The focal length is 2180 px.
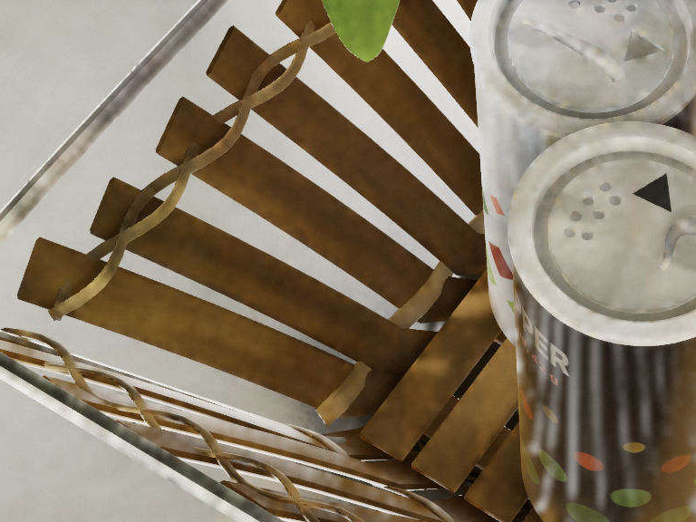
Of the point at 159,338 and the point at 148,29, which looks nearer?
the point at 159,338

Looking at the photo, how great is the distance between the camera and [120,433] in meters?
0.34

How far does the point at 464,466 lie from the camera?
17.20 inches

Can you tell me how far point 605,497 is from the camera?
39.8cm

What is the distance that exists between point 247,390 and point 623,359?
128mm

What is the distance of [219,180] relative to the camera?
40.0 centimetres

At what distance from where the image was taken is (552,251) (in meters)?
0.35

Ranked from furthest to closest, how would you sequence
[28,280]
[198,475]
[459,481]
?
[459,481] → [28,280] → [198,475]

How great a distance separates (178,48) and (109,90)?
120mm

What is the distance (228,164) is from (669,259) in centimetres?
9.0

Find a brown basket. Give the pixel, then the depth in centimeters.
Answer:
[426, 403], 44.5 centimeters

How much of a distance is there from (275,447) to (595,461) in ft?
0.20

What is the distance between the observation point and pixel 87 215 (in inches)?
19.10

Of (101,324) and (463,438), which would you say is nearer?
(101,324)

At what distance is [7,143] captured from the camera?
1.629 ft

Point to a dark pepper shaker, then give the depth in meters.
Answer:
[662,389], 0.359 meters

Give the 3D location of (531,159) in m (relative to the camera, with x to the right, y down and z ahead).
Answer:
(0.032, -0.018, 0.378)

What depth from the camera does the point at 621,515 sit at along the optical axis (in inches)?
15.91

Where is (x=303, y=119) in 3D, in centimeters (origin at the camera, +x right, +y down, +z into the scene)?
(-0.8, -2.7, 41.3)
